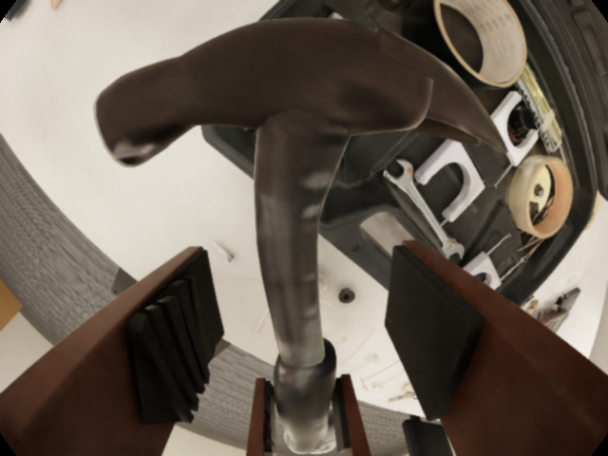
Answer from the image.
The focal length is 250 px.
Input: What's the depth to the hammer @ (316, 117)? Give it in cm. A rough figure will do.
Output: 5cm
Input: Please determine how far apart the yellow strip @ (530, 85) and the silver open end wrench @ (407, 180) are. Give it in cm. A rough figure will do.
Output: 17cm
Input: What's the distance between the tape roll @ (522, 217) and the hammer @ (316, 117)? Give it in cm. A rough figure will do.
Output: 25cm
Input: How far away does point (247, 142) sit from the point where this was shot? Give it in cm. A rough figure will do.
Output: 15cm
Input: Quick one: depth of the yellow strip @ (530, 85)? Give it in cm. A rough figure will do.
Output: 14cm
